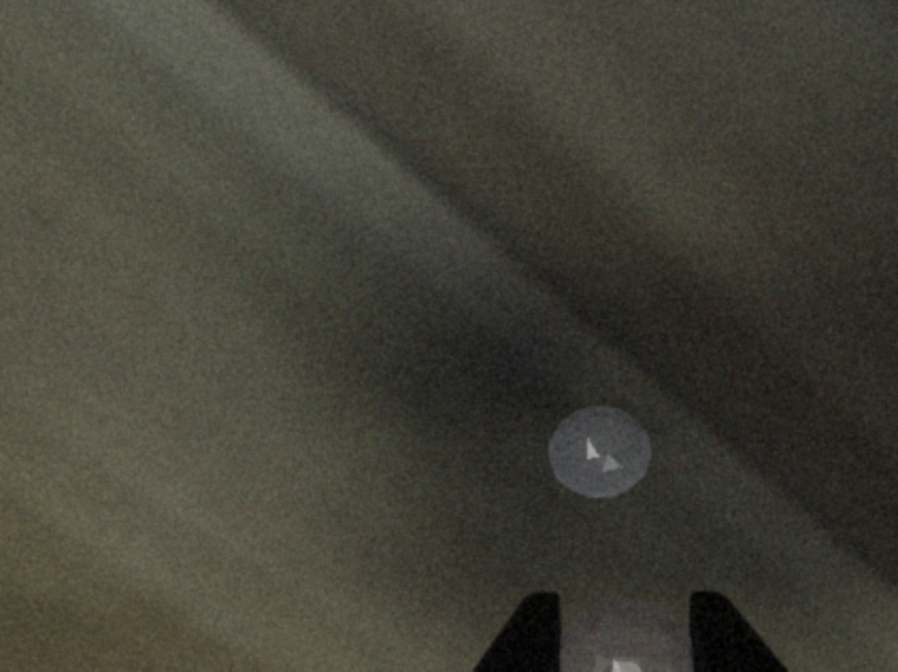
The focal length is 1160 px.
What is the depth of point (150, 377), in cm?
13.2
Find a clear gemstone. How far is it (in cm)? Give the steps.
Pixel: (594, 458)
Opposite edges: (549, 451), (650, 451)
Size in the image = 650 - 549 = 101 px
Physical size ≈ 1.2 cm
Distance from the camera = focal length · physical size / size in the image = 1160 · 1.2 / 101 = 13.8 cm
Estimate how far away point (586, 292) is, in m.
0.127
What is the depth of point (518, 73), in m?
0.115
